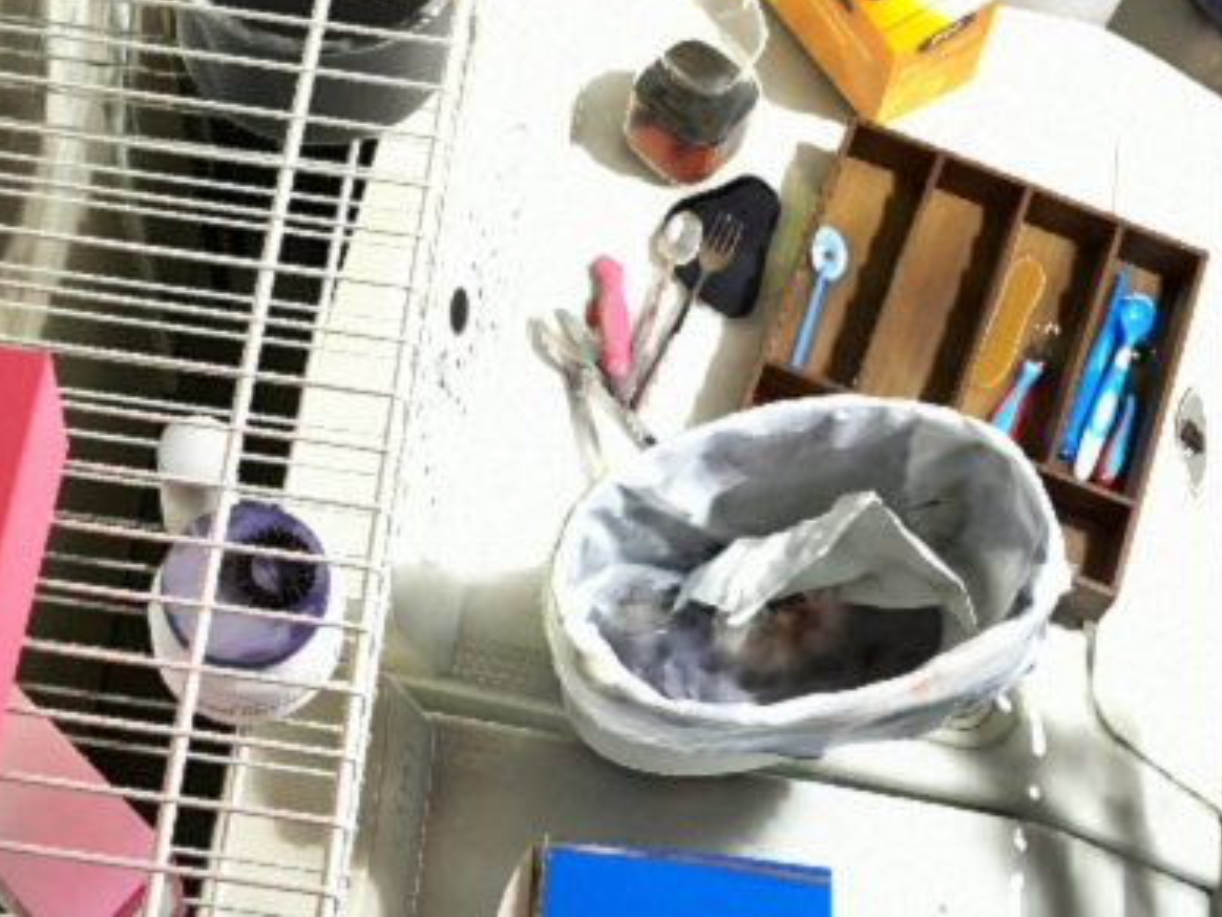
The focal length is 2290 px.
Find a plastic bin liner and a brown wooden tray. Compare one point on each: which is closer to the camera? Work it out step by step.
Plastic bin liner: pixel (889, 439), depth ≈ 144.3 cm
Brown wooden tray: pixel (949, 259), depth ≈ 178.5 cm
Depths: 144.3 < 178.5
Answer: plastic bin liner
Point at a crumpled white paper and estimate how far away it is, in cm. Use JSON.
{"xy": [861, 575], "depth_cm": 155.3}
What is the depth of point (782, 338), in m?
1.739
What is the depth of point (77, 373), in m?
2.050
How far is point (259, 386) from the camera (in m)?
2.689
